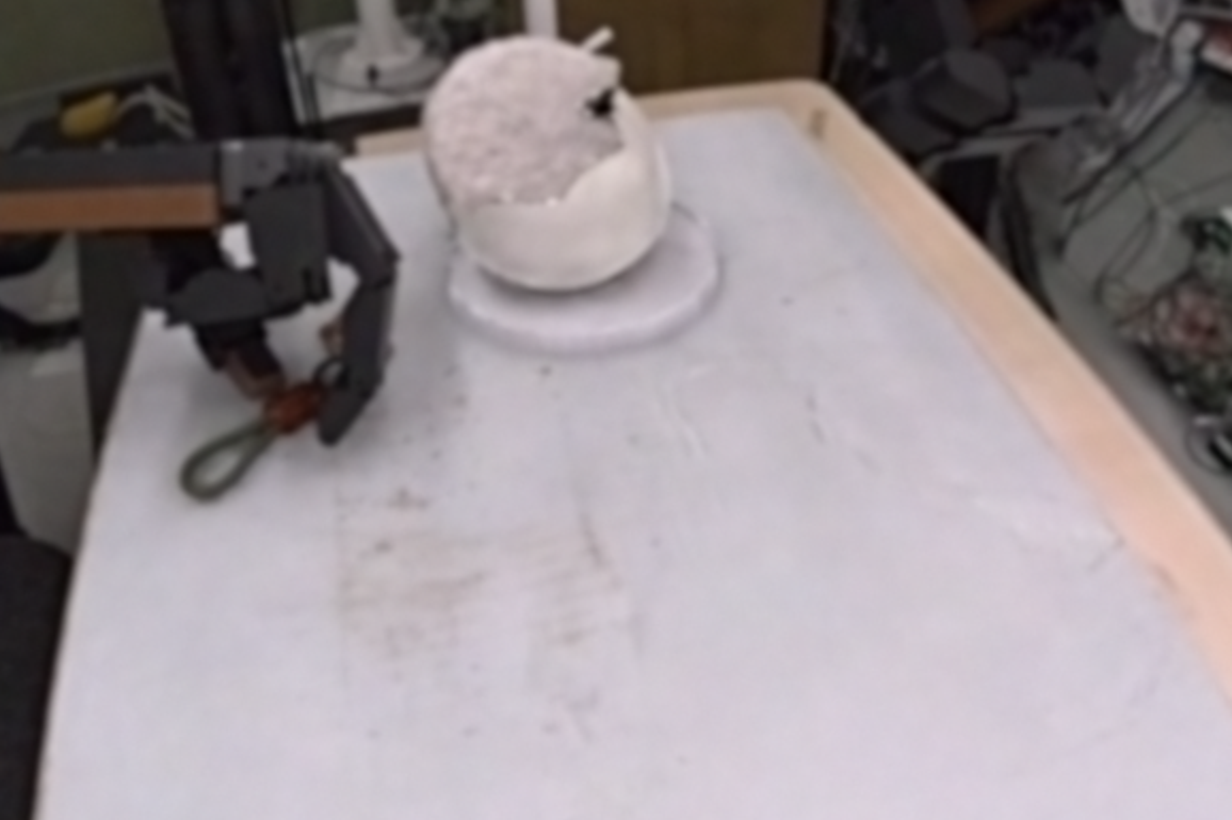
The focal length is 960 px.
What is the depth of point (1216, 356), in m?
1.494
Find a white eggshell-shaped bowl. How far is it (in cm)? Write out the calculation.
Location: (595, 222)
Opposite edges: (505, 276), (656, 139)
Apparent size = sqrt((656 - 505)^2 + (276 - 139)^2) = 204 px
Physical size: about 11.7 cm
Distance = focal length * physical size / apparent size = 960 * 11.7 / 204 = 55.1 cm
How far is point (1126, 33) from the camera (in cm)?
36.8
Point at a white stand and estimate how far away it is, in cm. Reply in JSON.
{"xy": [565, 324], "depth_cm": 54.7}
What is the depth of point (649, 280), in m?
0.579
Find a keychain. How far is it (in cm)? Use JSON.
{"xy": [288, 410], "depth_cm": 49.8}
